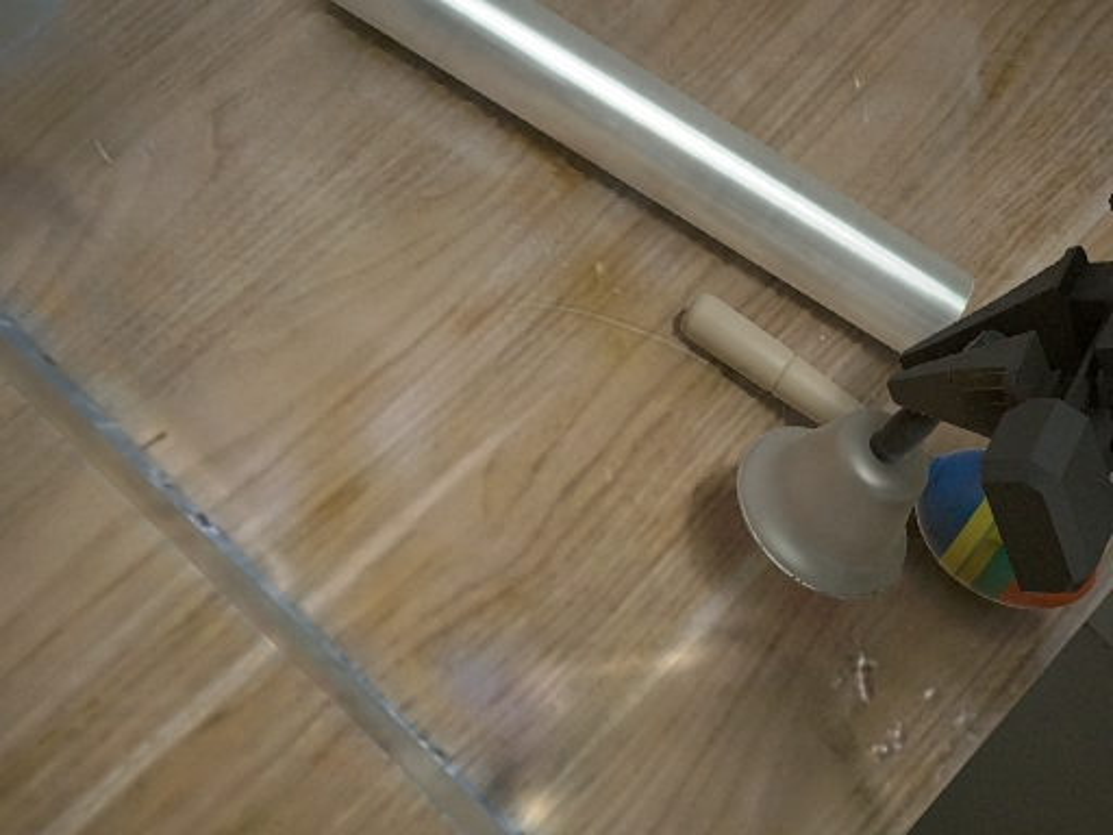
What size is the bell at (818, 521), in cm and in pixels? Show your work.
Physical size ≈ 6.9 cm
Opposite edges: (801, 584), (851, 411)
Size in pixels = sqrt((851 - 801)^2 + (584 - 411)^2) = 180 px
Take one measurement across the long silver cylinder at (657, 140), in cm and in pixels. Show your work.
Physical size ≈ 4.3 cm
Opposite edges: (630, 185), (686, 95)
Size in pixels = sqrt((686 - 630)^2 + (185 - 95)^2) = 106 px
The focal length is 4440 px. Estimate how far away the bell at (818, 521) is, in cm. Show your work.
Distance = focal length * physical size / size in pixels = 4440 * 6.9 / 180 = 170.2 cm
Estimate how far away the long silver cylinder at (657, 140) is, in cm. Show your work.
Distance = focal length * physical size / size in pixels = 4440 * 4.3 / 106 = 180.1 cm
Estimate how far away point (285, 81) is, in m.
1.752
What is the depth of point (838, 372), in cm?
181.7
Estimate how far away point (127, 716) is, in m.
1.552
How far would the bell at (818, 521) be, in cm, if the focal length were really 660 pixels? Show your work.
Distance = focal length * physical size / size in pixels = 660 * 6.9 / 180 = 25.3 cm
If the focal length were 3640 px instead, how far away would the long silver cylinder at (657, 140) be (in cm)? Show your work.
Distance = focal length * physical size / size in pixels = 3640 * 4.3 / 106 = 147.7 cm
